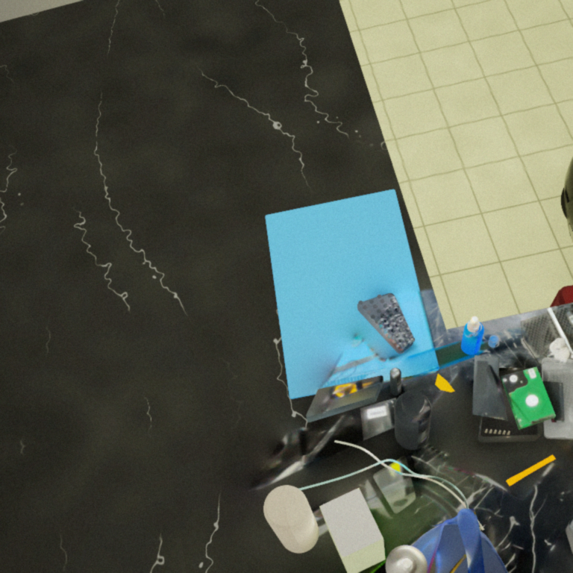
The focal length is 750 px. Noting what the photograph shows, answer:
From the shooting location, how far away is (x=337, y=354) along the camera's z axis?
1.523 metres

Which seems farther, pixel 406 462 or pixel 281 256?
pixel 281 256

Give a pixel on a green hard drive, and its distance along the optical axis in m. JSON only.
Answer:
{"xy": [532, 389], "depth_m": 1.379}

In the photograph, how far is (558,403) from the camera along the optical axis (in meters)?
1.370

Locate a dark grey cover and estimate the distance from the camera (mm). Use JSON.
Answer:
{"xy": [485, 392], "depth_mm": 1398}

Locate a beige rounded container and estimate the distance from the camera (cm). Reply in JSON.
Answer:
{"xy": [289, 527], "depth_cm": 117.7}

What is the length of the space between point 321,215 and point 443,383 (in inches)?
18.71

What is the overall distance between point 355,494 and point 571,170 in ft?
5.008

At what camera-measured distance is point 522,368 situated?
142.0cm

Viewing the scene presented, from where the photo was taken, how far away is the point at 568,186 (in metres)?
2.352

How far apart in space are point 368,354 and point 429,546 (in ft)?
1.363

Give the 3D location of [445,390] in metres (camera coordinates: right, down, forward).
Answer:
(0.306, 0.201, 1.458)

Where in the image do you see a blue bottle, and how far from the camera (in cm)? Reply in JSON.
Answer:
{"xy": [475, 329], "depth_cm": 140.2}

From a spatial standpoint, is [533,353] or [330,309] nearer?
[533,353]

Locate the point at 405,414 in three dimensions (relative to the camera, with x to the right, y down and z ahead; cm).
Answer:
(20.4, 21.9, 129.1)

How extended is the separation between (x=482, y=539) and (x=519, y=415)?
0.789 ft

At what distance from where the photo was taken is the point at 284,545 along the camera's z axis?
1311mm

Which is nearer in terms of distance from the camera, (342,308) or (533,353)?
(533,353)

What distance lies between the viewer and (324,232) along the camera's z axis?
5.485ft

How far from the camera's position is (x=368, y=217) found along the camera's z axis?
1676 mm

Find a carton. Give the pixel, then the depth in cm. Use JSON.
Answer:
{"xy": [356, 521], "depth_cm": 118.2}

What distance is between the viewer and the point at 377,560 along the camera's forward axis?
1301 mm
